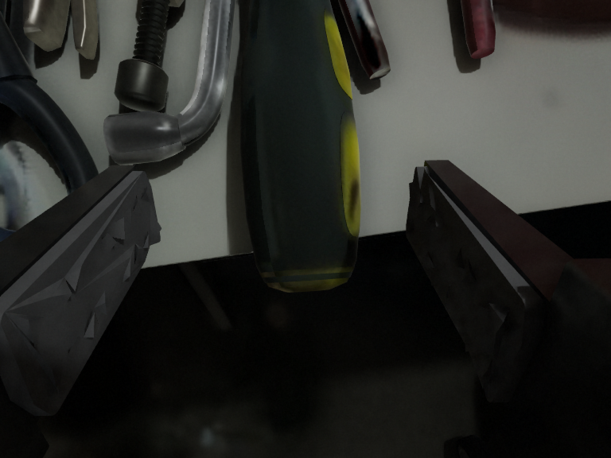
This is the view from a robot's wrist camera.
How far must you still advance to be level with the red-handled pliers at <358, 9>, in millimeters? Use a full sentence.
Looking down the gripper's axis, the fingertips are behind the red-handled pliers at <358, 9> by 70 mm.
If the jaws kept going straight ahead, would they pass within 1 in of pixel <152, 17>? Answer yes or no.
No
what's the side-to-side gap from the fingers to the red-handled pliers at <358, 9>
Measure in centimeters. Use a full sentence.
Taken left-right from the claw, the red-handled pliers at <358, 9> is located 2.2 cm right.
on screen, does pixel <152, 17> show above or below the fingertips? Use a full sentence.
Pixel <152, 17> appears above the fingertips in the image.
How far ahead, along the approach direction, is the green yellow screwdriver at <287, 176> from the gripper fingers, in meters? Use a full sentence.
For the fingertips to be even with the green yellow screwdriver at <287, 176>, the arm must advance 0.018 m.
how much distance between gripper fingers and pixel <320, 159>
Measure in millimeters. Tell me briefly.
The separation between the fingertips and pixel <320, 159> measures 22 mm.
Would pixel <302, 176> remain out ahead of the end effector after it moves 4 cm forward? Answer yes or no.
No
